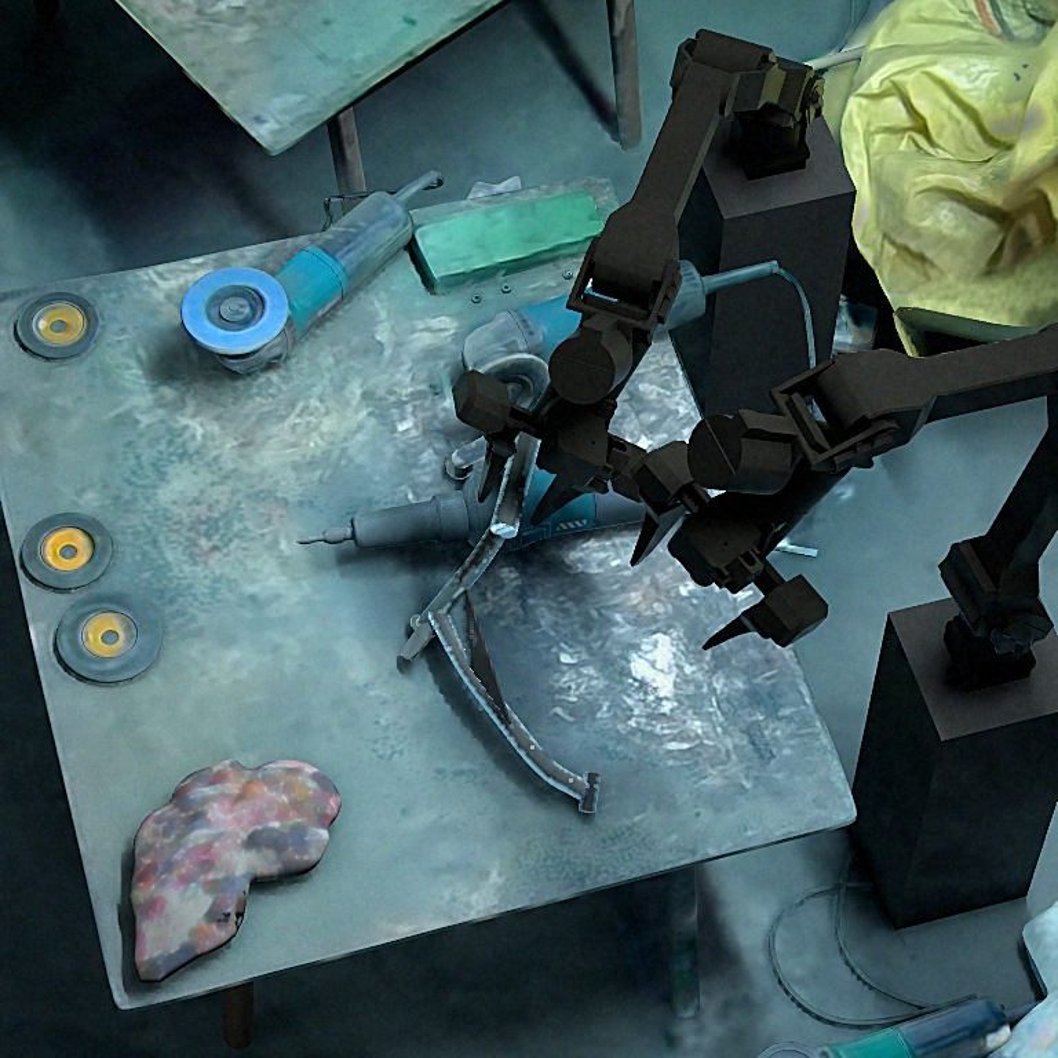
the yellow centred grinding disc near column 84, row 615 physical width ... 0.1 m.
